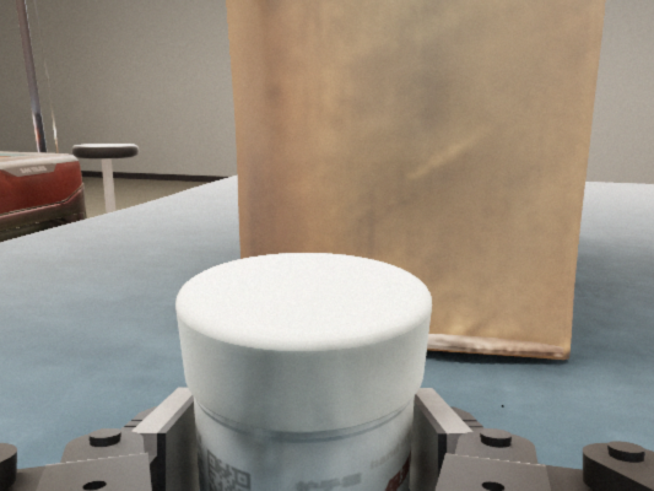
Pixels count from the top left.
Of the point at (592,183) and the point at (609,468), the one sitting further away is the point at (592,183).
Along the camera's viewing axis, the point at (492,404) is 18.2 cm out.
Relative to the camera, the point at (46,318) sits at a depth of 24.9 cm.
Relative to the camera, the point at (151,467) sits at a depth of 9.0 cm.
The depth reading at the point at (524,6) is 17.8 cm.
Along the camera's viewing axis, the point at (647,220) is 51.1 cm out.
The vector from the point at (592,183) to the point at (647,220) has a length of 29.4 cm.
